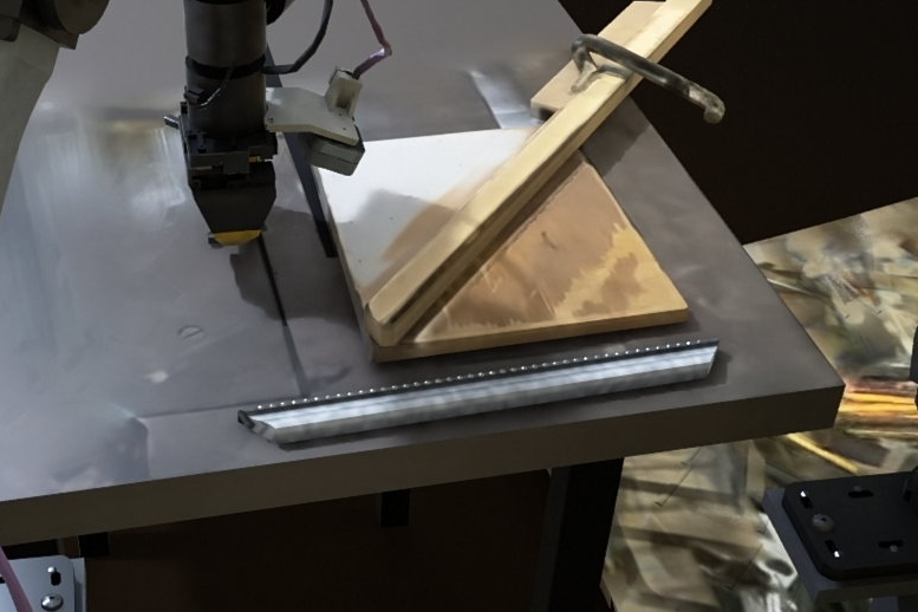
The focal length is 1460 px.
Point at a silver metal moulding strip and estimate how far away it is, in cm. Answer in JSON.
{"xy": [336, 409], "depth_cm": 94.4}
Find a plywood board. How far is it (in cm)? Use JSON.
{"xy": [440, 204], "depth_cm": 112.3}
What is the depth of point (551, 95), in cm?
122.4
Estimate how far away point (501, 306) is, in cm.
102.5
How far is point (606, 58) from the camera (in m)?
1.240
